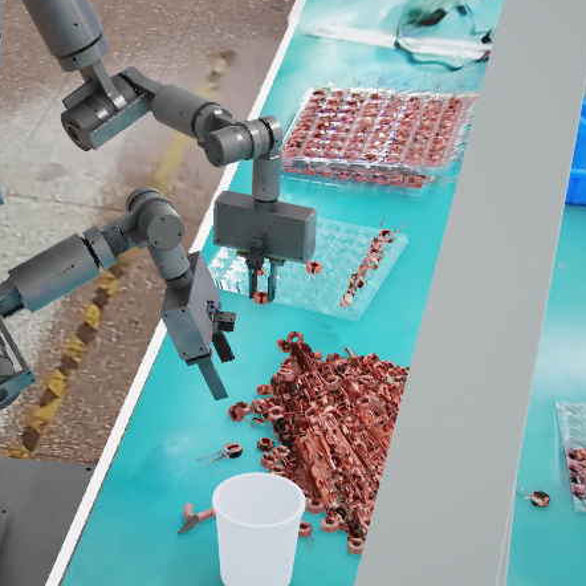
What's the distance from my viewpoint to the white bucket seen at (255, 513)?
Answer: The camera is 11.9 feet from the white bucket seen at (255, 513).
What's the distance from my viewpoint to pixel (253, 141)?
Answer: The camera is 13.3 feet from pixel (253, 141).
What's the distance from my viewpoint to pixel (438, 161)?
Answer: The camera is 15.2 feet from pixel (438, 161).
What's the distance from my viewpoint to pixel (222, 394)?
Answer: The camera is 12.3 feet from pixel (222, 394).
